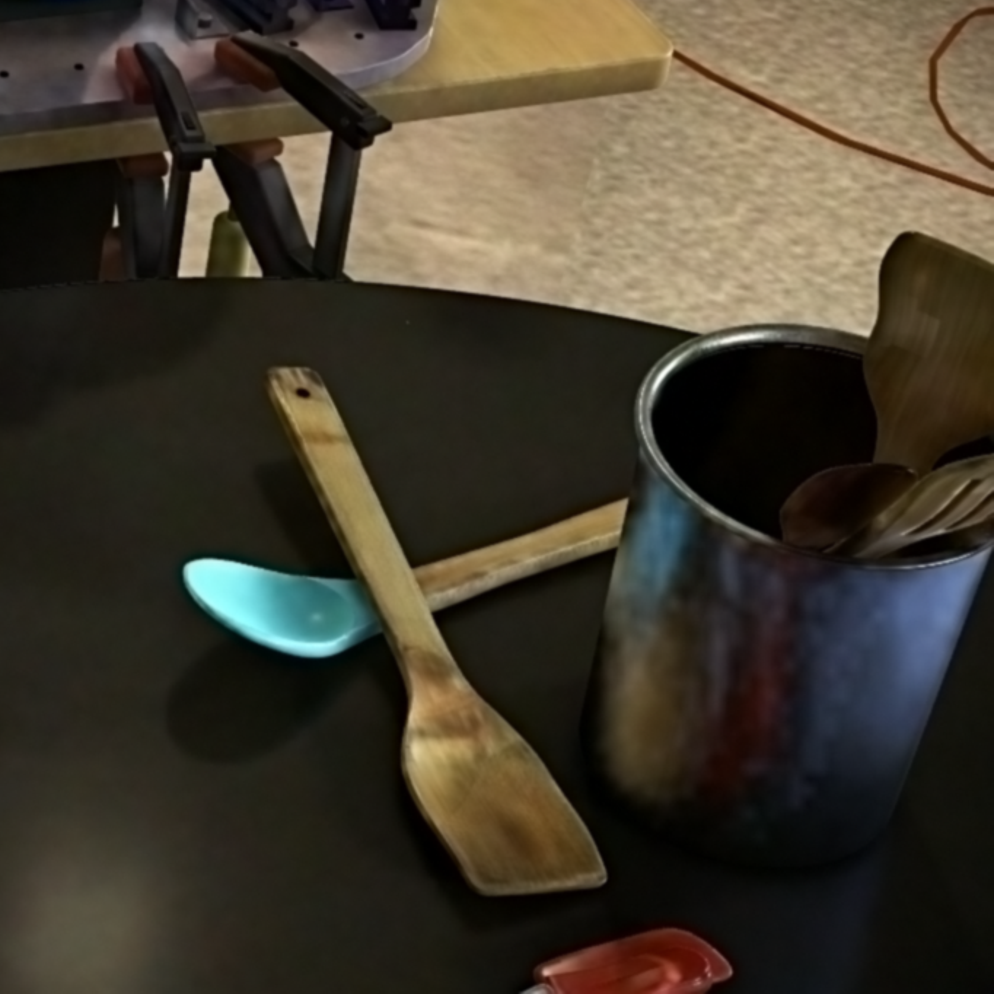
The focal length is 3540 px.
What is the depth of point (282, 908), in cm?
128.6
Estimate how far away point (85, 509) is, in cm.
146.2
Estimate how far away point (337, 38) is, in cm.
183.2
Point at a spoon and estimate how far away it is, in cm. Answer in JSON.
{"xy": [302, 605], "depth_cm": 141.4}
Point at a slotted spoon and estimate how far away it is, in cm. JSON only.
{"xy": [955, 491], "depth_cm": 117.0}
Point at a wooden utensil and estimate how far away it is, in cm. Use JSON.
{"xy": [455, 792], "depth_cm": 133.6}
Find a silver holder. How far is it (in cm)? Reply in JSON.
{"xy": [832, 662], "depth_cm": 127.2}
